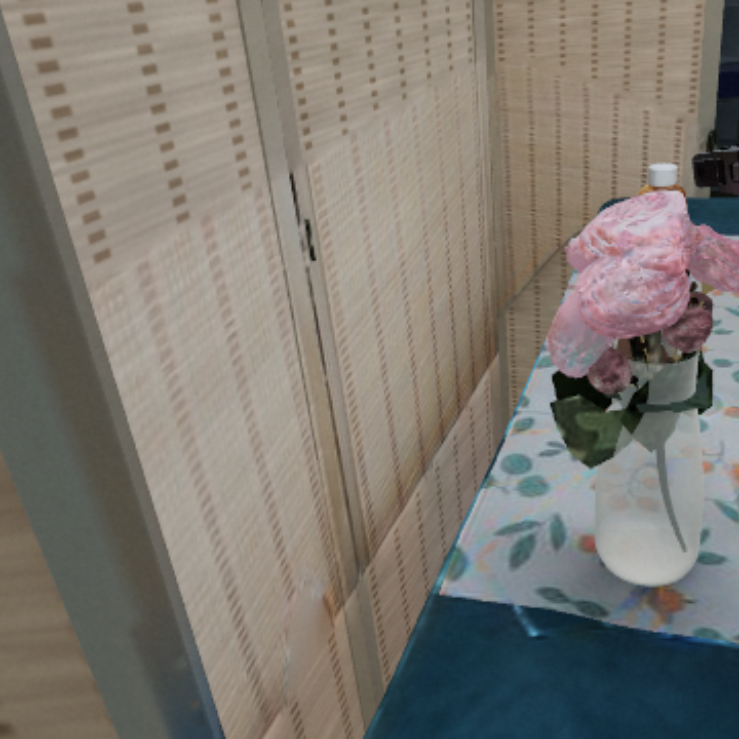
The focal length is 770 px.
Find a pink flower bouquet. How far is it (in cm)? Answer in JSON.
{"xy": [653, 278], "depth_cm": 46.6}
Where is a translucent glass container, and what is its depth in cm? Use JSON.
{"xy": [639, 526], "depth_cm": 56.8}
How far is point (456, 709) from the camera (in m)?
0.52
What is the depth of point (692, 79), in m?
1.46
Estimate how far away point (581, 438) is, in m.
0.55
